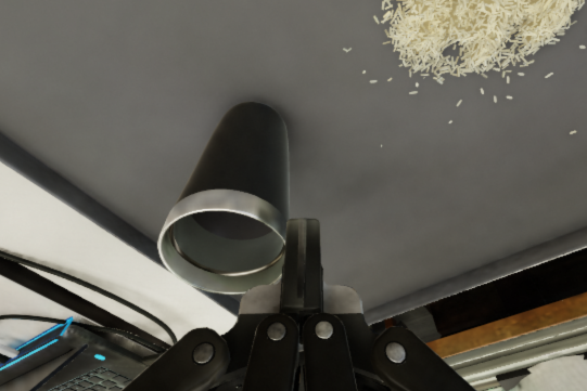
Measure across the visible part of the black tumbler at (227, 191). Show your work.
True size ≈ 14.0 cm
Endpoints: (215, 293), (238, 104)
Size in the image = √((238 − 215)² + (293 − 104)²) = 190 px
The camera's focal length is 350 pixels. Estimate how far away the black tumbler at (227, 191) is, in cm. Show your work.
Distance from the camera = focal length × true size / size in the image = 350 × 14.0 / 190 = 25.8 cm
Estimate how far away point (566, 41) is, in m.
0.272
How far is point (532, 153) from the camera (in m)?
0.334
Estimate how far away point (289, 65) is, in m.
0.281
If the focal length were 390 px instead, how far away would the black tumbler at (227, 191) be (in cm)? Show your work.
Distance from the camera = focal length × true size / size in the image = 390 × 14.0 / 190 = 28.7 cm
